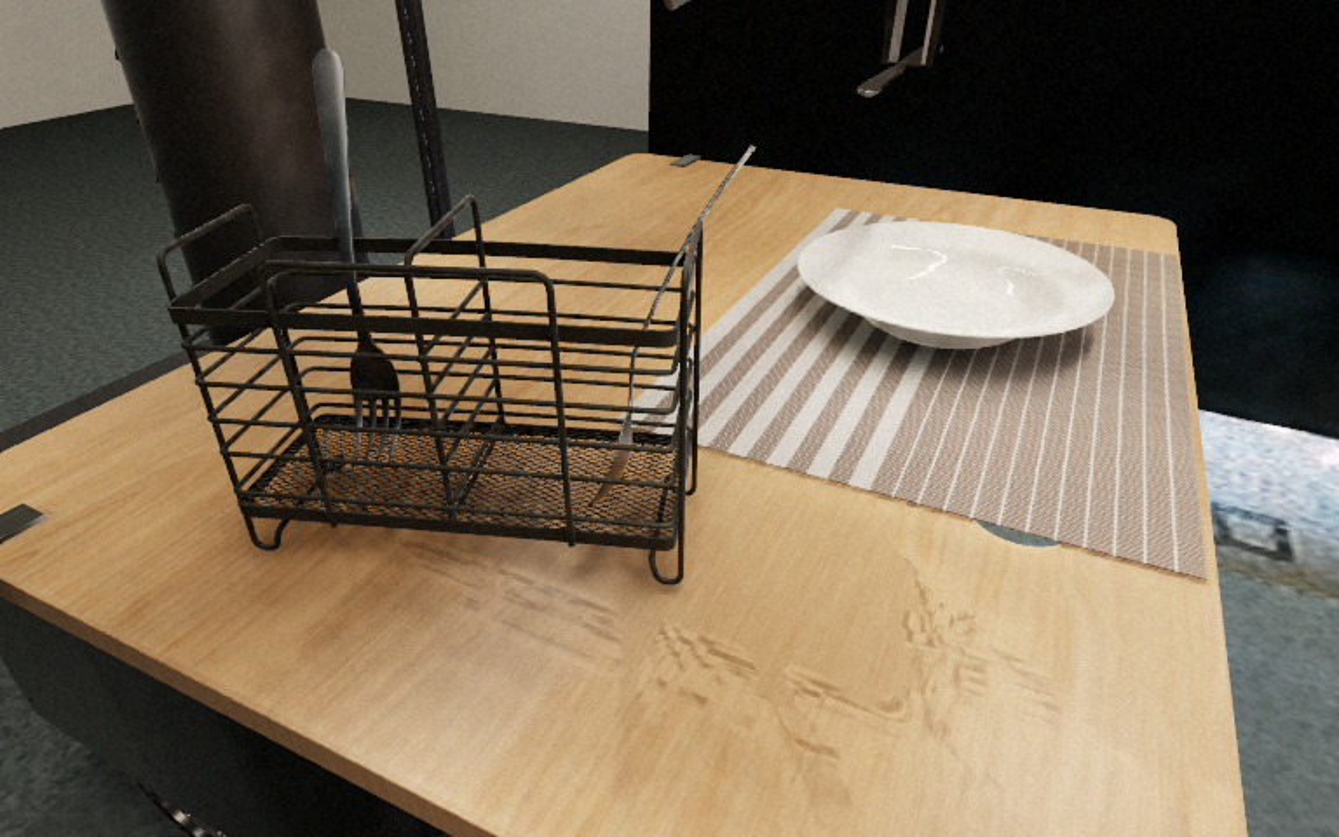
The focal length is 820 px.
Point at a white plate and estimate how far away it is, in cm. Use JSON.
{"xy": [858, 264], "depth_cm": 62.1}
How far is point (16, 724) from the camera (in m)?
1.034
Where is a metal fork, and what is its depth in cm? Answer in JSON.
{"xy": [325, 60], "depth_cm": 35.8}
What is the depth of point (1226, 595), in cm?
122.4
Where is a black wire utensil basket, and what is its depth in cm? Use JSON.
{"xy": [278, 314], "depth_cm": 30.0}
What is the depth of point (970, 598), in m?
0.353
